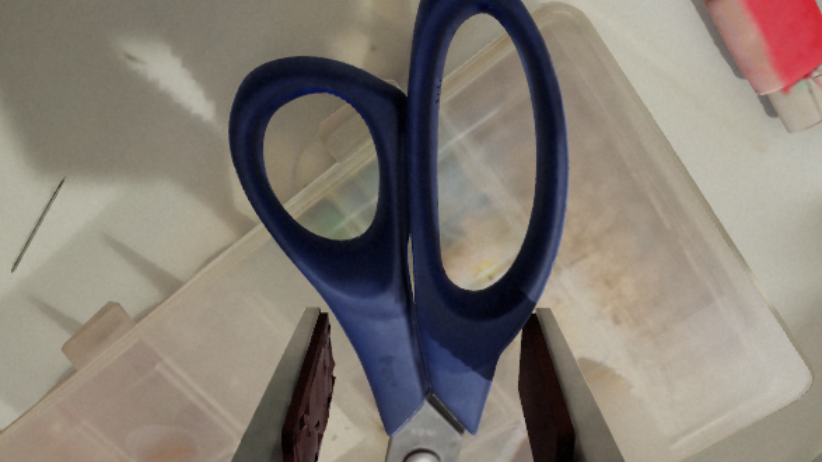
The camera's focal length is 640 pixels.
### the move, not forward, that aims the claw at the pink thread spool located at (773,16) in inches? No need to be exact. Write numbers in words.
right three inches, then up three inches

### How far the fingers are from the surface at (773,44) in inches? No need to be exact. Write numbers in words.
four inches

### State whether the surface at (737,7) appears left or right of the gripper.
right

